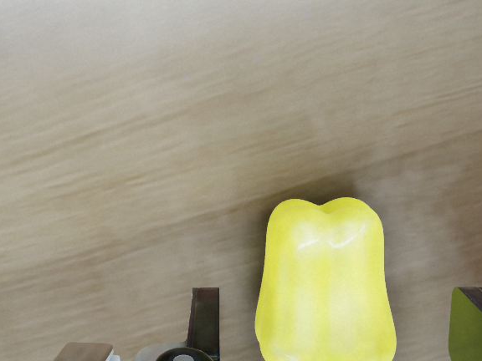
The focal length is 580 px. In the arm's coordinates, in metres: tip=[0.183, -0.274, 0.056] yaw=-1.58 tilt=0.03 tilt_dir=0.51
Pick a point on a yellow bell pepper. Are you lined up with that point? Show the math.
Yellow bell pepper: at (318, 261)
Spot straight below the gripper: (322, 291)
Error right in the picture ≈ -0.001 m
Error up in the picture ≈ 0.009 m
Picture right, in the arm's axes = (cos(yaw), sin(yaw)) = (cos(-1.58), sin(-1.58)) = (-0.009, -1.000)
Picture up, in the arm's axes = (-sin(yaw), cos(yaw)) = (1.000, -0.009)
Move = error right × picture right + error up × picture up = -0.001 × (-0.009, -1.000) + 0.009 × (1.000, -0.009) = (0.009, 0.001) m
Goal = tip + move = (0.183, -0.274) + (0.009, 0.001) = (0.192, -0.273) m
Distance to move = √(0.009² + 0.001²) = 0.009 m
Lined up (within 0.02 m)? 0.009 < 0.02, so yes
